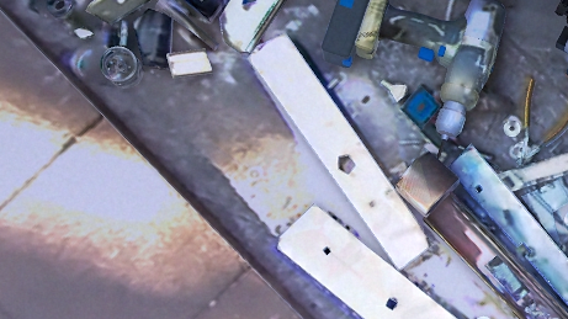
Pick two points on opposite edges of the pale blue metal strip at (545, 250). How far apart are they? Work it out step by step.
Actual size ~ 4.5 cm
Edges: (531, 263), (555, 242)
Apparent size = sqrt((555 - 531)**2 + (263 - 242)**2) = 32 px
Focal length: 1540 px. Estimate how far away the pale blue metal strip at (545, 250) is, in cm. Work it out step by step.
Distance from the camera = focal length * actual size / apparent size = 1540 * 4.5 / 32 = 216.6 cm
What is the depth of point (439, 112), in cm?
218.2
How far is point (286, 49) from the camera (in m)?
2.235
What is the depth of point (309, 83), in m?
2.226
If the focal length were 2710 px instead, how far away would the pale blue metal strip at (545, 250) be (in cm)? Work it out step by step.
Distance from the camera = focal length * actual size / apparent size = 2710 * 4.5 / 32 = 381.1 cm
